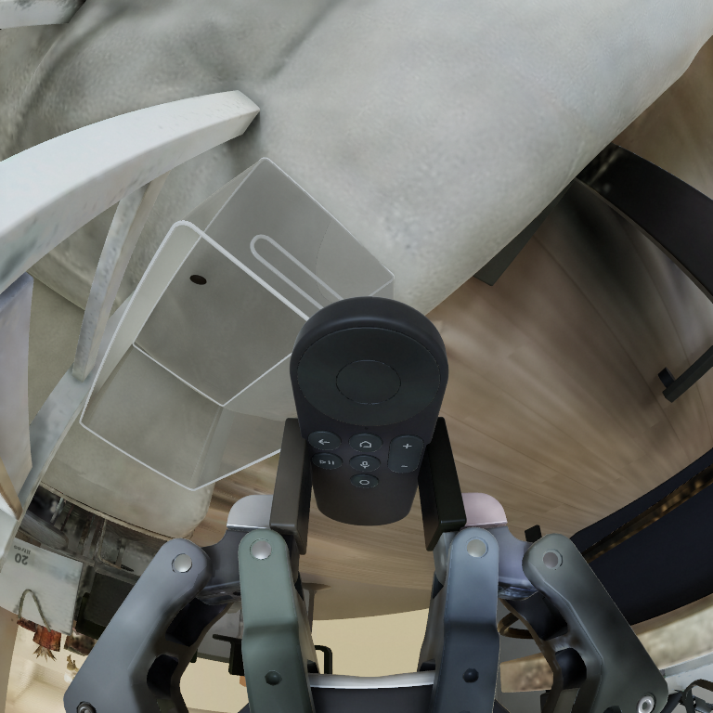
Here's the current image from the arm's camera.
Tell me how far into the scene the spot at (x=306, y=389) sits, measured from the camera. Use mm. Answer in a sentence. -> In camera coordinates, the spot at (x=306, y=389) has a depth of 87 mm.
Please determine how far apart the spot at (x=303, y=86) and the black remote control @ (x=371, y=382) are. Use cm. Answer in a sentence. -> distance from the spot at (x=303, y=86) to the black remote control @ (x=371, y=382) is roughly 24.4 cm
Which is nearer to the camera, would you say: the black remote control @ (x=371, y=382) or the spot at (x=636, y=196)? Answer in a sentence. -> Comparing how far the black remote control @ (x=371, y=382) and the spot at (x=636, y=196) are from the camera, the nearer is the black remote control @ (x=371, y=382).
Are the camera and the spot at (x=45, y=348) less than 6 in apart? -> No
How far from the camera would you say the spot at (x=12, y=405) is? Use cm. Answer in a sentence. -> The camera is separated from the spot at (x=12, y=405) by 12.2 cm.
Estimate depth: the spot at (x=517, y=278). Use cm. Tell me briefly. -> The spot at (x=517, y=278) is at a depth of 79.8 cm.
